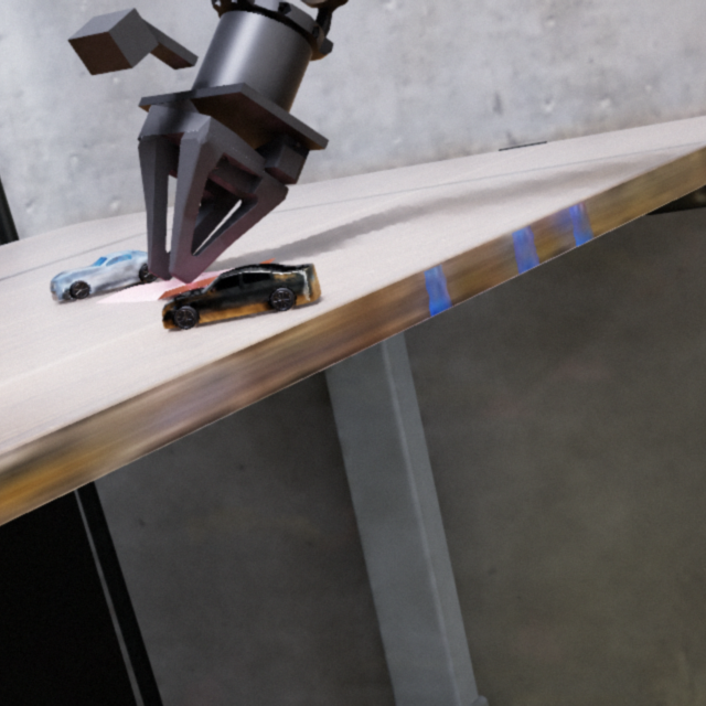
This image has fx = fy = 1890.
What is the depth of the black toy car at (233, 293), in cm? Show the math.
True span ≈ 7.3 cm
Opposite edges: (163, 307), (317, 278)
Span in the image = √((317 - 163)² + (307 - 278)²) = 157 px
Distance = focal length × true span / span in the image = 1890 × 7.3 / 157 = 87.9 cm
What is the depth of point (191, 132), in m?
1.039
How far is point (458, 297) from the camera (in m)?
0.939
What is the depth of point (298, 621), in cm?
181.0
